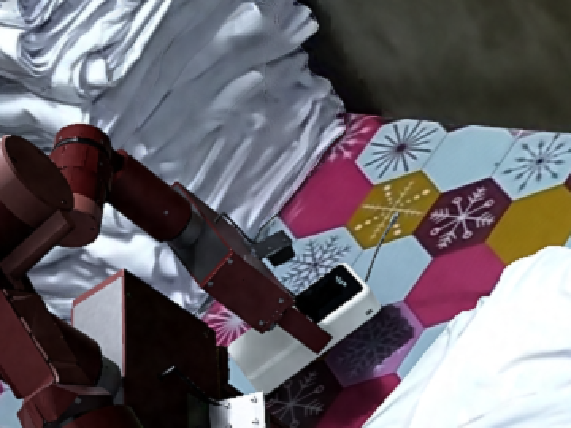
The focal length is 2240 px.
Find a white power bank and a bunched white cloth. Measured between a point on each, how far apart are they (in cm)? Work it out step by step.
White power bank: pixel (351, 301), depth ≈ 210.8 cm
Bunched white cloth: pixel (570, 332), depth ≈ 187.5 cm
Difference in the image plane ≈ 19.2 cm
Depth difference = 210.8 − 187.5 = 23.3 cm
Distance = √(difference in the image plane² + depth difference²) = √(19.2² + 23.3²) = 30.2 cm
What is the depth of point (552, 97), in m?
2.328
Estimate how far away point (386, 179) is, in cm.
237.6
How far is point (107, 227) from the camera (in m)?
2.294
